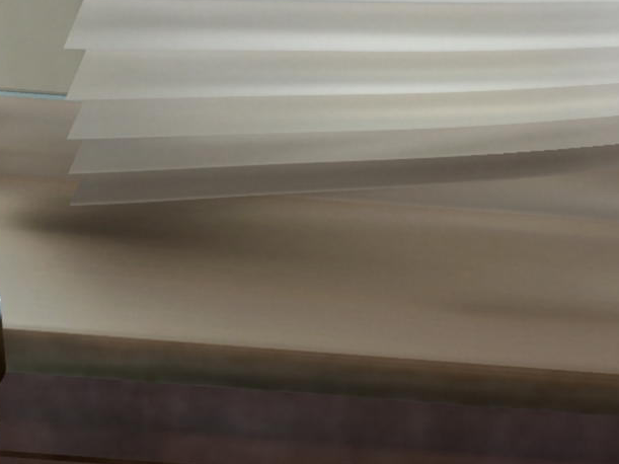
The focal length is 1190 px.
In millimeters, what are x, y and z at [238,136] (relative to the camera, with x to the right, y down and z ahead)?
(-25, -34, 429)

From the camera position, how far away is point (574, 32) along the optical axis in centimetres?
39.5

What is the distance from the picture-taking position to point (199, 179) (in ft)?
1.406

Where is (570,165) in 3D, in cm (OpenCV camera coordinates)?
(9.0, -2.3, 41.0)

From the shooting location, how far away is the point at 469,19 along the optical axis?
1.331 ft

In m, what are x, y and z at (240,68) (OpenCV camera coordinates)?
(-0.024, -0.057, 0.415)

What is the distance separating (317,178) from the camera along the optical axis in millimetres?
422

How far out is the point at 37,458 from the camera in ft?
1.313

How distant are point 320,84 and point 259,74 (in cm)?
2.2

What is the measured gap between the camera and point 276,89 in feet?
1.324

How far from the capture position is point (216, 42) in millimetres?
399

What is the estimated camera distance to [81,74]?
41.7 centimetres

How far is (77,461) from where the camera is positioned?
0.400 m
